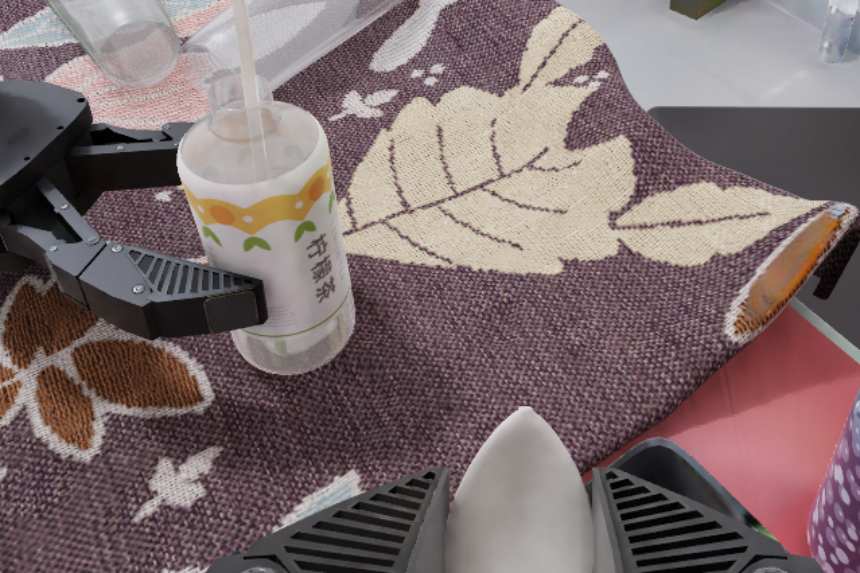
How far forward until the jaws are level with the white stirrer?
198 mm
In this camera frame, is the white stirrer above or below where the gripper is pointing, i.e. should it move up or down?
up
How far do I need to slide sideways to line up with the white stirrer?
116 mm left
